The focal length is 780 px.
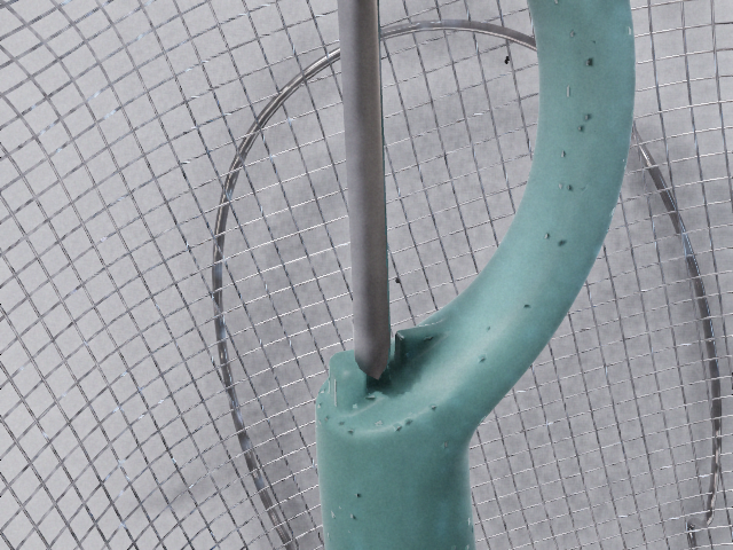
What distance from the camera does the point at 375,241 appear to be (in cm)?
7.5

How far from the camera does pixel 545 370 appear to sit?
0.715 ft

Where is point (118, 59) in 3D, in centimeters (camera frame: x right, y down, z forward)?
(-5.5, -4.8, 17.5)

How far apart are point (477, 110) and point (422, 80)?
0.051 ft

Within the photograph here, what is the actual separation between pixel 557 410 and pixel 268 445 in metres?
0.082

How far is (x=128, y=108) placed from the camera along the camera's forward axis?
179 millimetres

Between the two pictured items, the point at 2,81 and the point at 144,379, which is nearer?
the point at 2,81

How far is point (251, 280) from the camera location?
0.198 metres

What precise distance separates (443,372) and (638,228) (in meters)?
0.140

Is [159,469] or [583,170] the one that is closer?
[583,170]

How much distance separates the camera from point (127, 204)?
0.187m

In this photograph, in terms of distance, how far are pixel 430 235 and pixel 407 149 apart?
0.023 metres

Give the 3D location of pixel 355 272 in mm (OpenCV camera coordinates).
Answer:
(-1, 0, 79)

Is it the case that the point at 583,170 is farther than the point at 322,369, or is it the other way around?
the point at 322,369

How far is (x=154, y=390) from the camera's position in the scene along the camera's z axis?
206 mm

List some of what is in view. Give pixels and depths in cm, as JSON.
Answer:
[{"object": "teal green peeler", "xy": [402, 384], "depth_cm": 8.4}, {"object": "silver wire mesh basket", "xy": [230, 182], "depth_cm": 17.7}]

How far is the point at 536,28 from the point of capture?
0.259ft

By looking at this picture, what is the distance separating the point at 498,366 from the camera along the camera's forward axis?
0.082 metres
